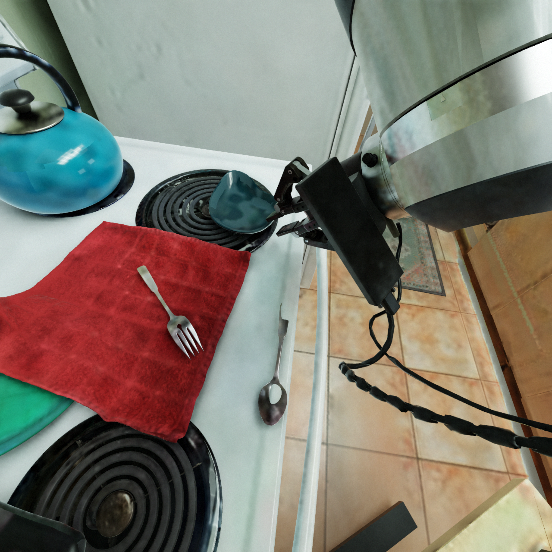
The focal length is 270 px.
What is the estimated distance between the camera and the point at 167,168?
54.5 centimetres

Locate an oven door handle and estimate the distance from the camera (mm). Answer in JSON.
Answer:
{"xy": [308, 483], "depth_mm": 321}

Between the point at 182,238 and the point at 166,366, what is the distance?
0.19m

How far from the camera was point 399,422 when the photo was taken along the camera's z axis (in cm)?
113.9

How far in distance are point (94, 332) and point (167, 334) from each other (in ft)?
0.27

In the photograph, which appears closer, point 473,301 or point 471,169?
point 471,169

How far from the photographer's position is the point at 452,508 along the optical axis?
0.99m

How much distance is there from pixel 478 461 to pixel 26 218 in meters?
1.59

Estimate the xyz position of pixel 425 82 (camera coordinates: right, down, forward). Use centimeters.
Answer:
(6.8, -8.8, 12.4)

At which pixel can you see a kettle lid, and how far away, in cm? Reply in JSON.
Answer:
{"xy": [17, 111], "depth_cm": 38.0}

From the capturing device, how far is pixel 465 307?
4.912 feet

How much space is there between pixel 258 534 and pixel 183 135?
34.74 inches

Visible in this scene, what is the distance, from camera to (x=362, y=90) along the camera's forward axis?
2.129ft

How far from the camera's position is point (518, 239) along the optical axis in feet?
4.13

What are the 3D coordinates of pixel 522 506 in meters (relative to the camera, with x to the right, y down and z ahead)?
(0.365, 0.342, 0.404)

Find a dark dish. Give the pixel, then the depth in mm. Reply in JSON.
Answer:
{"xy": [243, 214], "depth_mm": 462}

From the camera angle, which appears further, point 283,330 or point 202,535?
point 283,330

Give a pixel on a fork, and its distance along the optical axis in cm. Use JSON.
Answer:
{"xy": [186, 323], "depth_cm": 33.6}

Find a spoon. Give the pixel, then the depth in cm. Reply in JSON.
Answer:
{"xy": [269, 417], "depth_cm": 28.9}

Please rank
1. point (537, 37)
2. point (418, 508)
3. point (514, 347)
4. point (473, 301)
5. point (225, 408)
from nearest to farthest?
point (537, 37) → point (225, 408) → point (418, 508) → point (514, 347) → point (473, 301)

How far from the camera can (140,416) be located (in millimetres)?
280

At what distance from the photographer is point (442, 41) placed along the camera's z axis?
0.12 metres
